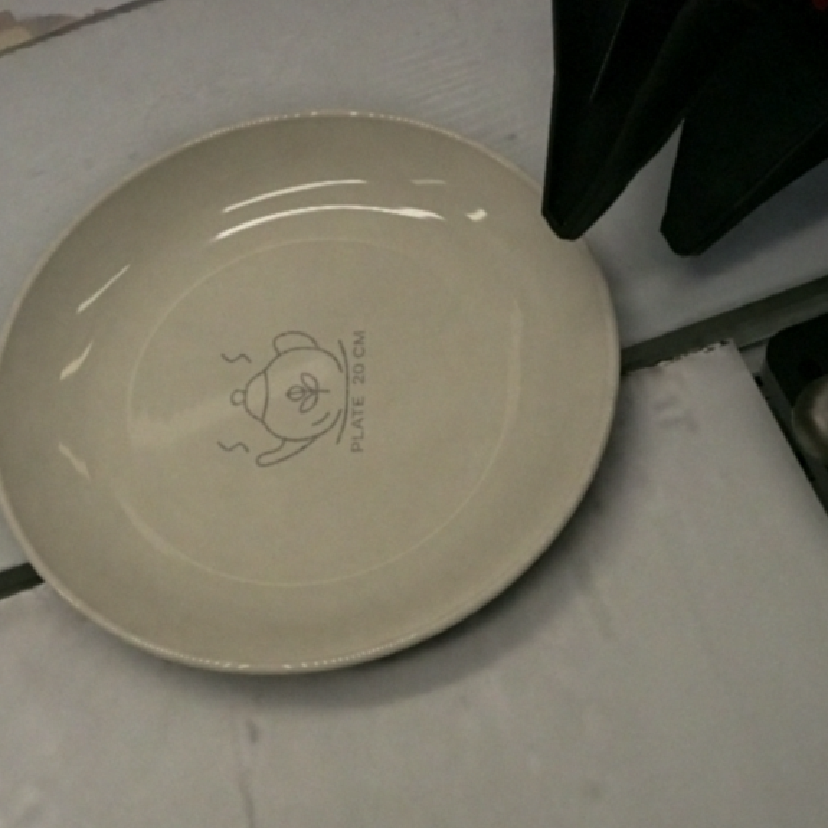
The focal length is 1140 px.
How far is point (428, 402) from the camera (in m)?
0.36
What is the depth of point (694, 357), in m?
0.36
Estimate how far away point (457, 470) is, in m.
0.35
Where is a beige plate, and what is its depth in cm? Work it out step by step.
Location: (388, 470)
Opposite edges: (13, 536), (591, 247)
Apparent size = √((591 - 13)² + (536 - 247)²) = 646 px
Physical size ≈ 19.9 cm
Distance = focal length · physical size / apparent size = 1140 · 19.9 / 646 = 35.1 cm
